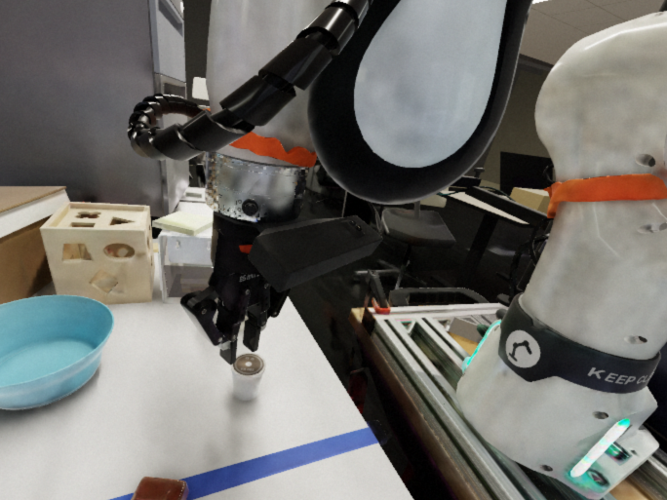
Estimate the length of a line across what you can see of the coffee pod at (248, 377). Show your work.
Actual size ≈ 6.2 cm
Opposite edges: (248, 353), (248, 400)
Size in pixels = 400 - 353 = 47 px
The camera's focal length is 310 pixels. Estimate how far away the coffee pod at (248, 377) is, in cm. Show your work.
Depth = focal length * actual size / size in pixels = 310 * 6.2 / 47 = 40.9 cm
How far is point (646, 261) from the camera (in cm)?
23.3
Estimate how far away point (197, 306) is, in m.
0.282
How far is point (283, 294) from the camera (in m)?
0.371
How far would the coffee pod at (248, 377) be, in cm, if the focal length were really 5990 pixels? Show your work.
Depth = focal length * actual size / size in pixels = 5990 * 6.2 / 47 = 790.2 cm
